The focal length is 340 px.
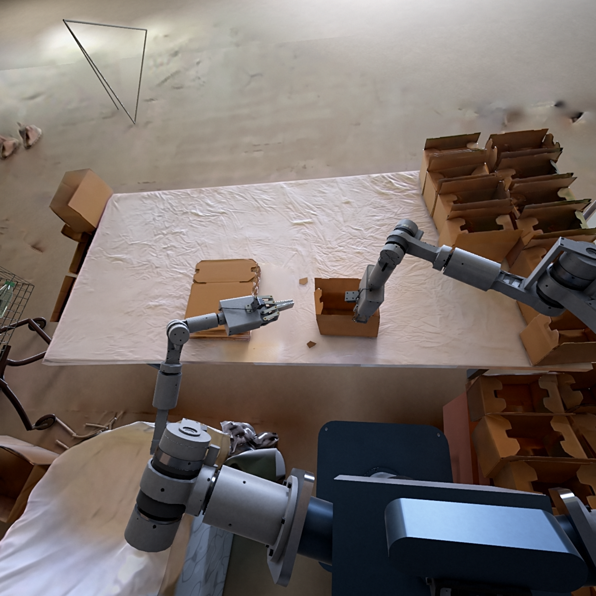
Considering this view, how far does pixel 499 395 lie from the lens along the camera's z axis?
1.219m

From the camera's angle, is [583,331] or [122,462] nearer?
[583,331]

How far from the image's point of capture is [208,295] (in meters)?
1.227

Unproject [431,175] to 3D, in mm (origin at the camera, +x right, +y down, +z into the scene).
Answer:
(490, -447, 1235)

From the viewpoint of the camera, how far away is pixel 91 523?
1208 mm

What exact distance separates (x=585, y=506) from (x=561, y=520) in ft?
0.128

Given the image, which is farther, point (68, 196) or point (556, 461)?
point (68, 196)

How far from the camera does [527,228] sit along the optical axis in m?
1.055

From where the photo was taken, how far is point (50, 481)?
4.041ft

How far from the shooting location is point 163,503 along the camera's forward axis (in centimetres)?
49.0

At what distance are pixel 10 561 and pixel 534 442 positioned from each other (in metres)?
1.676

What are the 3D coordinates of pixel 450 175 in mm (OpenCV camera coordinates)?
(569, -458, 1259)

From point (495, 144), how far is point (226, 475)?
1380mm

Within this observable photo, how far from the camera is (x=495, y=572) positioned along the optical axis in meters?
0.282

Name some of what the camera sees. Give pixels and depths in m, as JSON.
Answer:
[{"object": "wire shopping cart", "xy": [44, 422], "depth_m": 1.856}, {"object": "brown box", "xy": [85, 214], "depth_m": 1.523}]

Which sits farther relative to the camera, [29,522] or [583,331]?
[29,522]

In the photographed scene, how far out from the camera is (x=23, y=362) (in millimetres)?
1782
